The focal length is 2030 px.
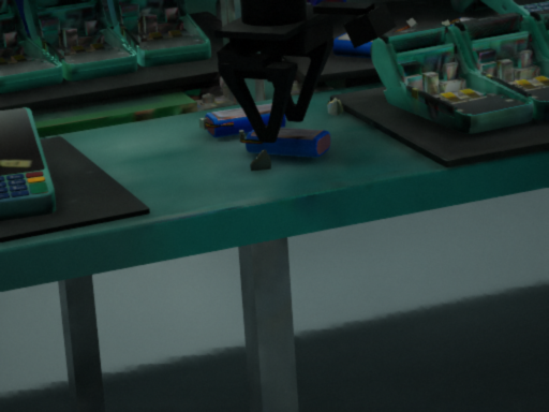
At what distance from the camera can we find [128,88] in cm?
195.7

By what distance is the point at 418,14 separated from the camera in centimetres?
217.6

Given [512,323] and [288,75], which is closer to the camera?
[288,75]

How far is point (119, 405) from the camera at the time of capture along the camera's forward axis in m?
3.229

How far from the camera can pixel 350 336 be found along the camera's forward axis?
344.1 cm

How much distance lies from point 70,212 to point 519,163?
0.390 metres

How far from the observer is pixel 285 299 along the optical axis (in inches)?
80.16

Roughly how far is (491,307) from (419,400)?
40.6 cm

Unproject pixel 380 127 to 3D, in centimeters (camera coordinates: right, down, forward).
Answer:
(9.5, -7.1, 183.4)

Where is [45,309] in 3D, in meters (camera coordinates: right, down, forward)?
(-0.412, 0.186, 3.653)

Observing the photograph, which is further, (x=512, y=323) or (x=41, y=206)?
(x=512, y=323)

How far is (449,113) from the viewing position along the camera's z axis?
1.795 meters

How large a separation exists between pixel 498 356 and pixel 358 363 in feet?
0.747

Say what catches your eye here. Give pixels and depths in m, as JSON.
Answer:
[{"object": "black mat", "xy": [76, 177], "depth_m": 1.745}, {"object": "open payment terminal", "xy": [416, 63], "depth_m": 1.870}]

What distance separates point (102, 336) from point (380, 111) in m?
1.714

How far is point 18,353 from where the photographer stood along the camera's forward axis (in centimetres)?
346.2

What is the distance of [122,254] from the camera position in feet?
5.346

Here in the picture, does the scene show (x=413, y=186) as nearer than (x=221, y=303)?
Yes
